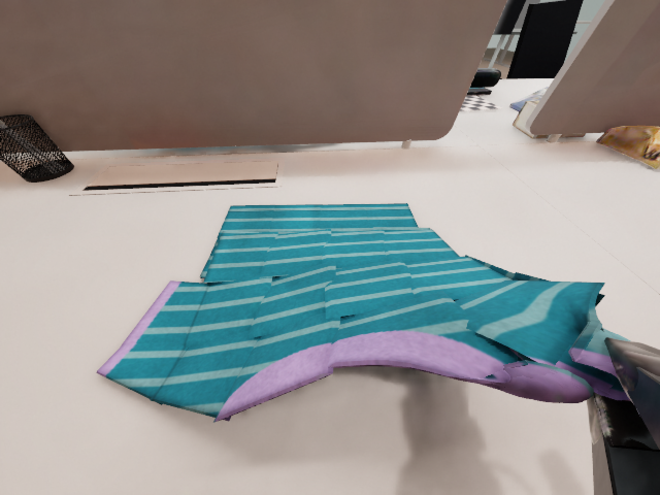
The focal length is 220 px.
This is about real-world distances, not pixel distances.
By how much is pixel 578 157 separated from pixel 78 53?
103.9 centimetres

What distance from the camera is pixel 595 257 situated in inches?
12.52

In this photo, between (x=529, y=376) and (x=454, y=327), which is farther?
(x=454, y=327)

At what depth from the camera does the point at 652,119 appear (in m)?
0.551

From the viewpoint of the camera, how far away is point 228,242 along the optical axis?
12.44 inches

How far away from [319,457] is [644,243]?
0.547 m

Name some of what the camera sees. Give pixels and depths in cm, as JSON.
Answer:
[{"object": "black mesh pen holder", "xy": [68, 165], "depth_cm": 48.7}, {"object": "chequered sheet", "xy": [476, 102], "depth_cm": 80.1}, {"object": "cable hatch lid", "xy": [180, 172], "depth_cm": 46.9}]

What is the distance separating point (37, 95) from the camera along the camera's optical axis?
409 mm

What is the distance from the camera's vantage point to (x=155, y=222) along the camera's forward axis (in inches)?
14.41

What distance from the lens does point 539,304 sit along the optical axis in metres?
0.134

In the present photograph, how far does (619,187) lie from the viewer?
439mm

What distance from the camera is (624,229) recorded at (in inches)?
14.07

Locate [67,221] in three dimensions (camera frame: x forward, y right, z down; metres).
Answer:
(0.367, -0.442, -0.044)

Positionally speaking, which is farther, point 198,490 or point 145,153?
point 145,153

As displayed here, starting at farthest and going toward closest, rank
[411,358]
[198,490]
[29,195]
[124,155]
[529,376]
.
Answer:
[124,155] > [29,195] > [198,490] > [411,358] > [529,376]

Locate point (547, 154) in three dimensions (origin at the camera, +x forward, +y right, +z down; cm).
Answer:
(53.5, 53.2, -22.9)

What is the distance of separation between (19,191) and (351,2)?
702 mm

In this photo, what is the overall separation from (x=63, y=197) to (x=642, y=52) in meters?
1.175
